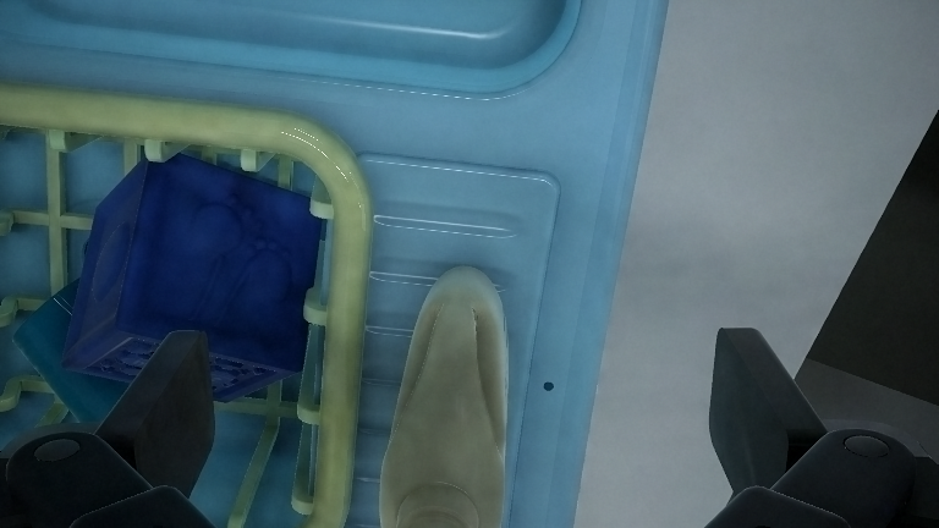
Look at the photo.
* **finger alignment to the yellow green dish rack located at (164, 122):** Left 7.7 cm, up 2.5 cm.
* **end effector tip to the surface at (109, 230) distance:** 16.0 cm.
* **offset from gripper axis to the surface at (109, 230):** Left 10.7 cm, down 1.5 cm.
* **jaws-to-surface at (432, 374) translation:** Left 0.7 cm, down 1.9 cm, forward 3.1 cm.
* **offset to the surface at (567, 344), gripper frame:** Right 2.9 cm, down 4.0 cm, forward 9.3 cm.
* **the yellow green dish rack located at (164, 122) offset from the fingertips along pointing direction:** 8.5 cm.
